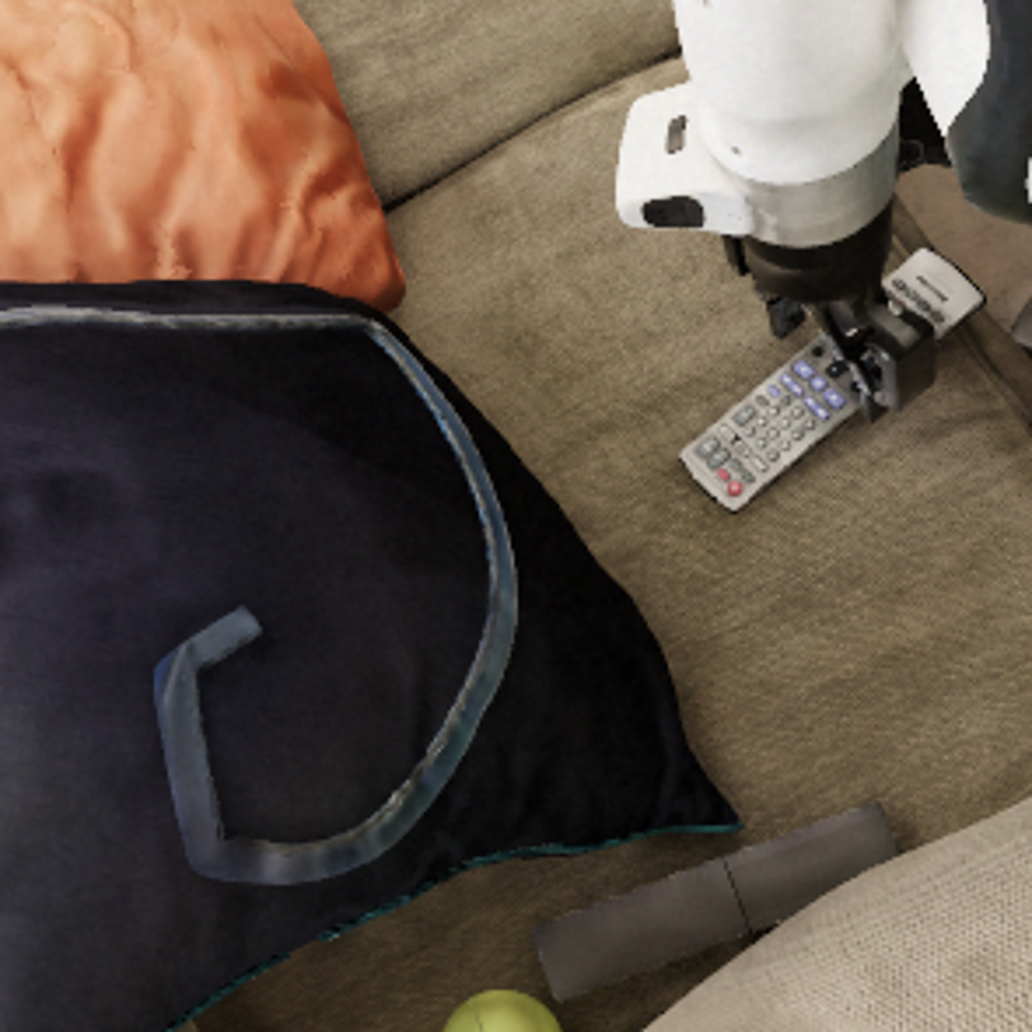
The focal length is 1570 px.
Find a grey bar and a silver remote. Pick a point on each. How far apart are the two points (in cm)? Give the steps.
Grey bar: pixel (697, 897), depth ≈ 79.3 cm
Silver remote: pixel (820, 379), depth ≈ 89.4 cm
Offset across the image ≈ 28.4 cm
Depth offset = 89.4 - 79.3 = 10.1 cm
Total distance = √(offset across the image² + depth offset²) = √(28.4² + 10.1²) = 30.1 cm
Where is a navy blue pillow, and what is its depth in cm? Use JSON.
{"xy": [85, 680], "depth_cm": 60.5}
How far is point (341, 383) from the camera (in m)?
0.792
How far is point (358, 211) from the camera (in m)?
1.007
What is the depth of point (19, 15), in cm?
97.5
